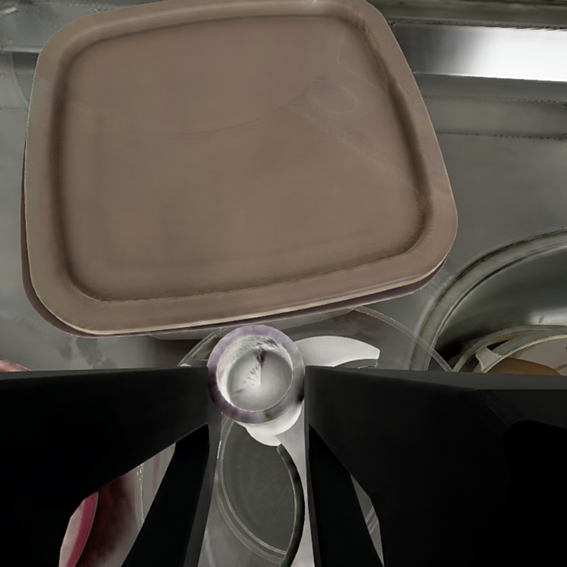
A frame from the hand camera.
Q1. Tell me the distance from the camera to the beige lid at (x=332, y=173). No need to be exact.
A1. 18 cm.

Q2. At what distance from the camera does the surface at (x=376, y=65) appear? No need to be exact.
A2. 20 cm.

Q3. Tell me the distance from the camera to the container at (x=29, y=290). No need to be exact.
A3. 16 cm.

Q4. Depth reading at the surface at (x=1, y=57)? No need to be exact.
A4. 29 cm.

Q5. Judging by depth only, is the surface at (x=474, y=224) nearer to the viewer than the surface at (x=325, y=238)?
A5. Nope.

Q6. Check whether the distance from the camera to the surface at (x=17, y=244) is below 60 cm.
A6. Yep.

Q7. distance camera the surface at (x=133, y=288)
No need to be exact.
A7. 16 cm.

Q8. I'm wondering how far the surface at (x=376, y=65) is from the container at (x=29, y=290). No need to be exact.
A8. 17 cm.

